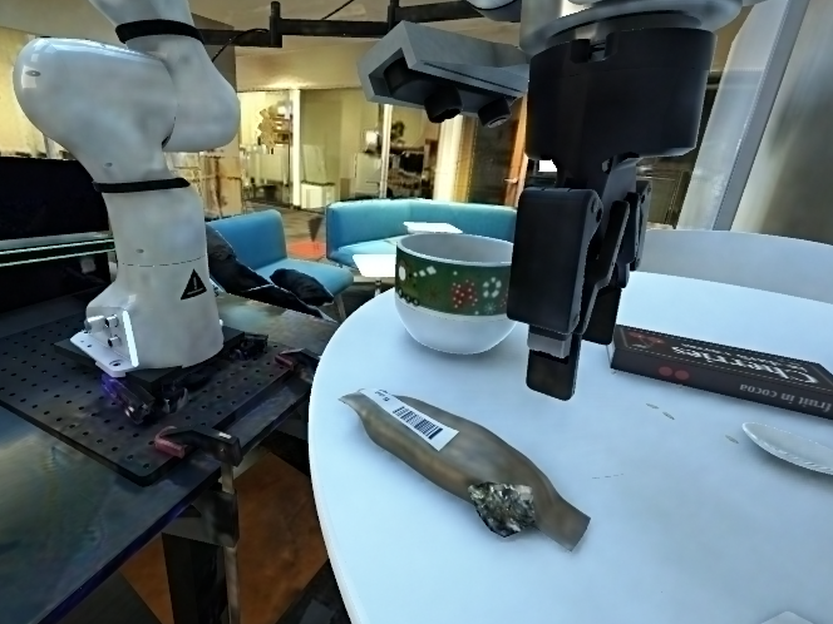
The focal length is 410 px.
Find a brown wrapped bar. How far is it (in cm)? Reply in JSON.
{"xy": [528, 495], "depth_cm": 19.8}
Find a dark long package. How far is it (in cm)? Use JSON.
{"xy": [696, 356], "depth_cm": 33.7}
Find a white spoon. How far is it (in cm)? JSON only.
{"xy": [812, 457], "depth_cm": 24.9}
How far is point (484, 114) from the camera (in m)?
0.263
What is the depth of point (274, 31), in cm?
78.5
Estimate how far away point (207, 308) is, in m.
0.573
